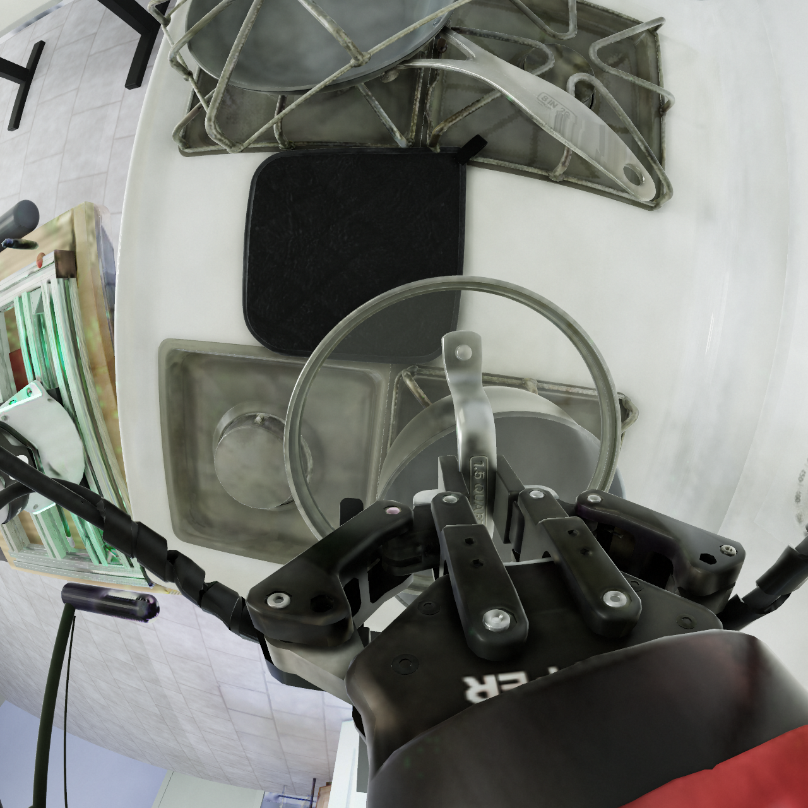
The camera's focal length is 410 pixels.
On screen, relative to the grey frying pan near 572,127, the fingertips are lower.
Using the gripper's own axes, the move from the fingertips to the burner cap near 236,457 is 6.9 in to the left, 2.3 in down and 6.6 in forward.
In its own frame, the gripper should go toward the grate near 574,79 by 4.3 in to the right and 10.4 in up.
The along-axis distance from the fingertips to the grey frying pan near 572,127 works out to 2.0 in.
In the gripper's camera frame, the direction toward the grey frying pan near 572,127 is up.
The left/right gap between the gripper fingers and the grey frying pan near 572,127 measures 2.6 in to the right.
